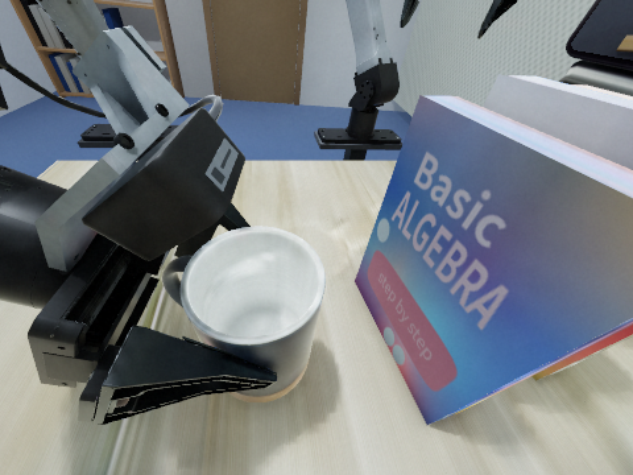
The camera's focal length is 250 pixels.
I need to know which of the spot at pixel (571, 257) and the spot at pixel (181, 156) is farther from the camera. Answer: the spot at pixel (571, 257)
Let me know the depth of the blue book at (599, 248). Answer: 102 millimetres
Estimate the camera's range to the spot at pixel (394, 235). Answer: 224 millimetres
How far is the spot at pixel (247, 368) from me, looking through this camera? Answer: 123 millimetres
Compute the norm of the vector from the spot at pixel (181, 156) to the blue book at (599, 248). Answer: 149 millimetres
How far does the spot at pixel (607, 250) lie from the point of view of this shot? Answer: 100 millimetres
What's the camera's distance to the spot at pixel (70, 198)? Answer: 64 millimetres
